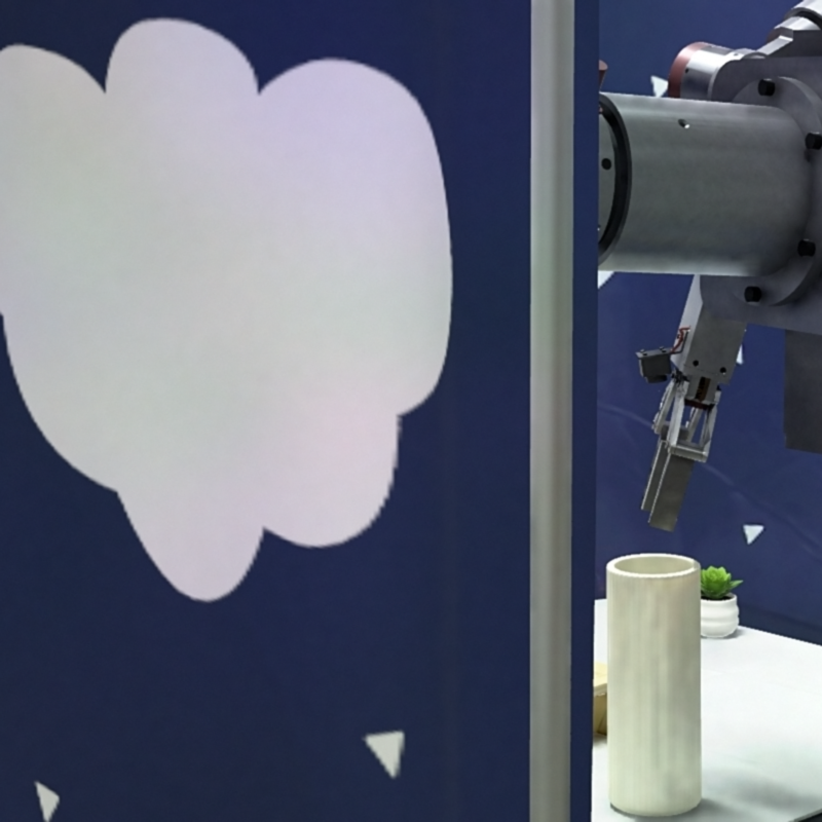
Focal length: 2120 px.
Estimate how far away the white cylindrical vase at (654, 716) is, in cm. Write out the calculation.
Physical size ≈ 21.3 cm
Edges: (654, 554), (654, 815)
Size in the image = 815 − 554 = 261 px
Distance from the camera = focal length × physical size / size in the image = 2120 × 21.3 / 261 = 173.0 cm
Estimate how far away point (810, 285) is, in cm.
125.6
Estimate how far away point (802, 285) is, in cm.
125.4
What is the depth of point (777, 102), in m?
1.271
